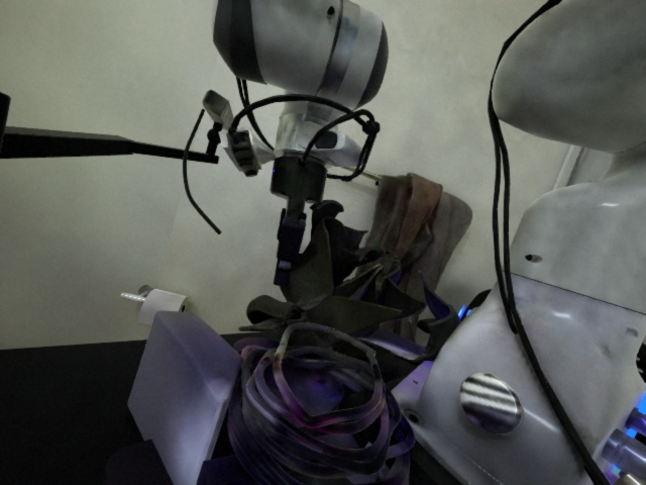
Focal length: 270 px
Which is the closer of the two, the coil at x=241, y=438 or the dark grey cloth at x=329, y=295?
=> The coil.
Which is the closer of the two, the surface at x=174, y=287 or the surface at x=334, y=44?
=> The surface at x=334, y=44.
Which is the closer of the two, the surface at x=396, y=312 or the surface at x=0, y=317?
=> The surface at x=396, y=312.
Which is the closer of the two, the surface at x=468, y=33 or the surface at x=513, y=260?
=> The surface at x=513, y=260.
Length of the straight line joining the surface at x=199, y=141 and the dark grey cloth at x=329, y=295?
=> 77.2cm.
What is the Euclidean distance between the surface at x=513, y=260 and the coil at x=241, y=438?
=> 27.6cm.
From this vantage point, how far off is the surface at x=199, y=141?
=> 86.4cm.
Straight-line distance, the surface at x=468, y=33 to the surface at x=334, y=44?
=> 100.8cm.
